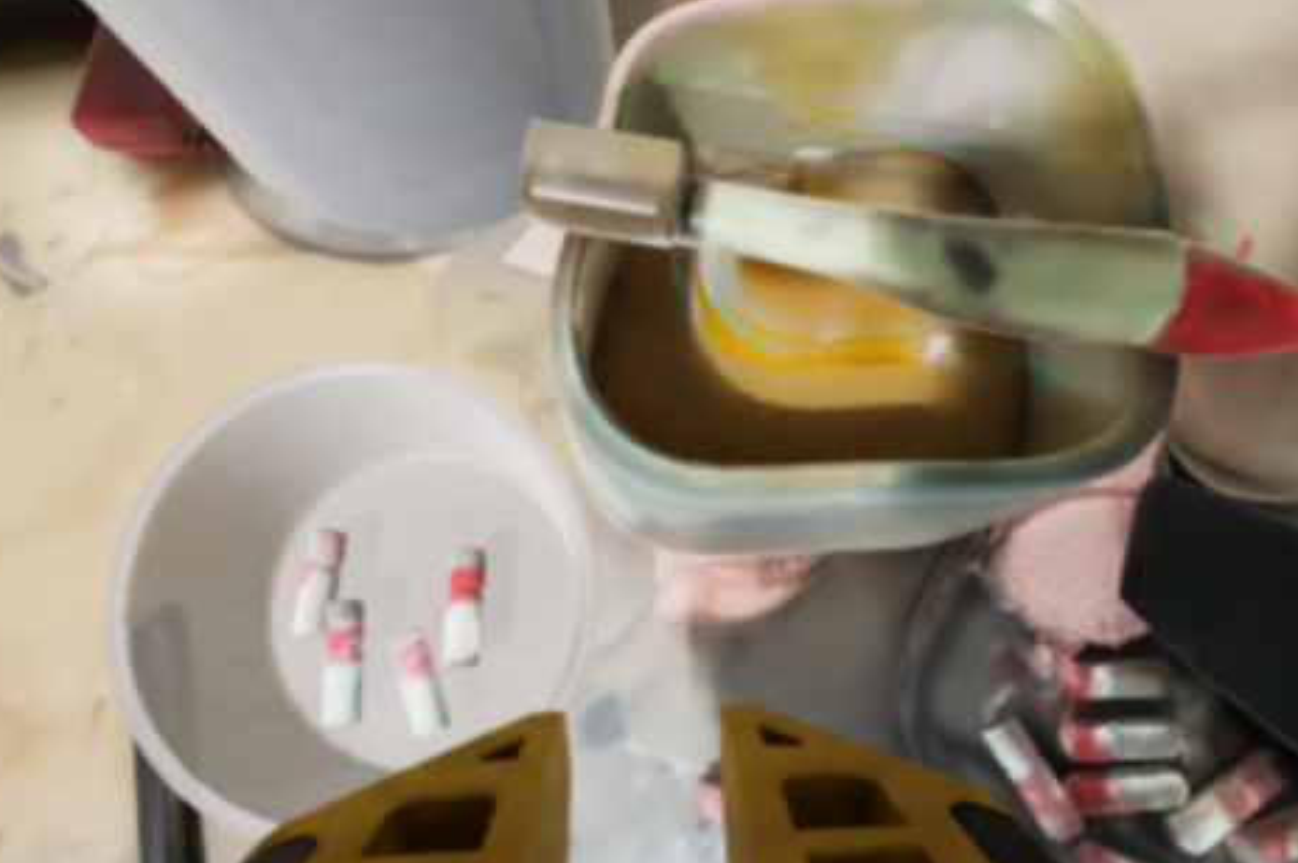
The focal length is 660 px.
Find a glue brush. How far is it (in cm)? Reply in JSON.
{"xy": [848, 245], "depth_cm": 10.8}
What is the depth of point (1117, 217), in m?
0.130
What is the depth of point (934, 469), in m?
0.105
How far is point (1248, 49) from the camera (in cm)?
15.1
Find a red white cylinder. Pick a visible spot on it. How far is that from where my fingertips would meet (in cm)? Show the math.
Where the fingertips would meet: at (644, 730), depth: about 9.3 cm
Red white cylinder: at (1232, 788), depth: about 14.0 cm
Ahead = object depth - fingertip depth = 14.0 - 9.3 = 4.7 cm
Right of the fingertips: about 12.3 cm
Down from the fingertips: about 3.0 cm
Total distance = sqrt(ahead^2 + right^2 + down^2) = sqrt(4.7^2 + 12.3^2 + 3.0^2) = 13.5 cm
